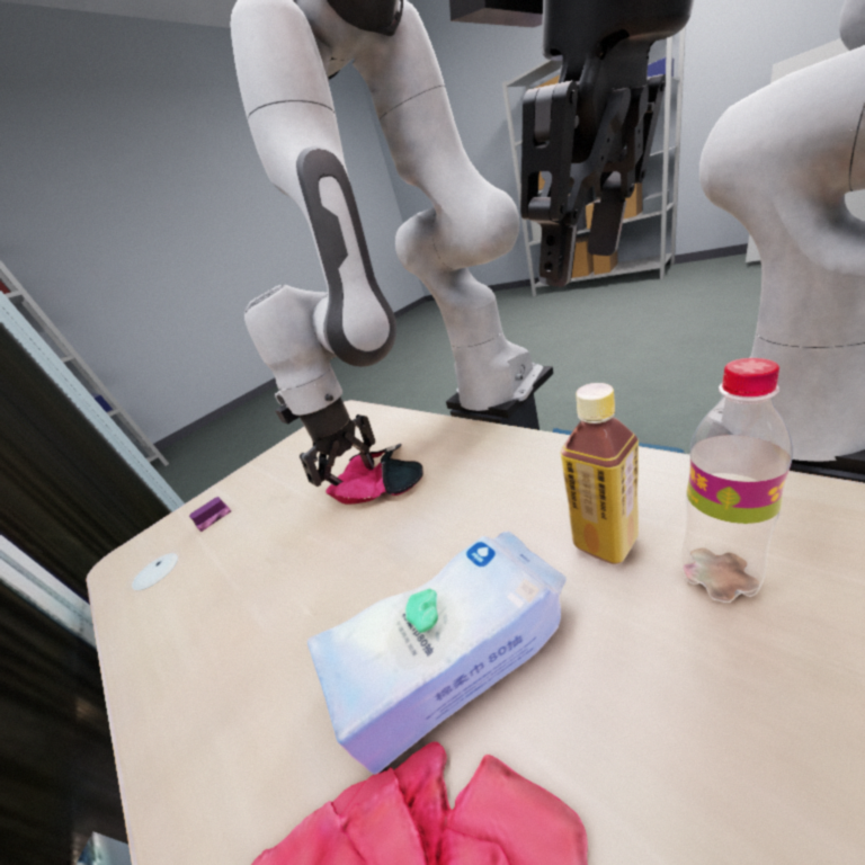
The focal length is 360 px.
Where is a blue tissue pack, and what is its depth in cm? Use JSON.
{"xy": [357, 669], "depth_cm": 30.9}
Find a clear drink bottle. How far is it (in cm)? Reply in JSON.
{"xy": [725, 500], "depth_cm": 28.1}
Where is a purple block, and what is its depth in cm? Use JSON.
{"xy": [216, 510], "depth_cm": 72.5}
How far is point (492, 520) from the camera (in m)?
0.514
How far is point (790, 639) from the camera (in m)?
0.305
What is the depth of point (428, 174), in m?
0.557
